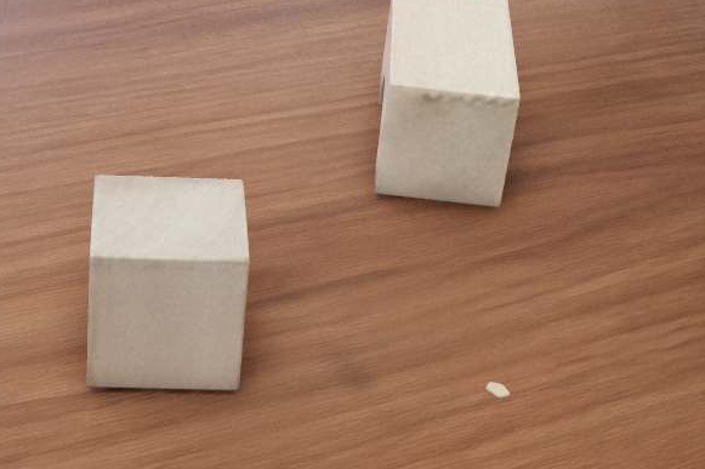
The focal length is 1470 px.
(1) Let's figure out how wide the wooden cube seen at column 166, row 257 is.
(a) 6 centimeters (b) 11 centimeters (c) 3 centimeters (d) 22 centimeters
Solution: c
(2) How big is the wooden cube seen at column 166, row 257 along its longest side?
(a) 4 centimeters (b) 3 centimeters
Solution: a
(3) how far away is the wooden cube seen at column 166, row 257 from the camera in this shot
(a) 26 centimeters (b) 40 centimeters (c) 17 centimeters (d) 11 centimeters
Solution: a
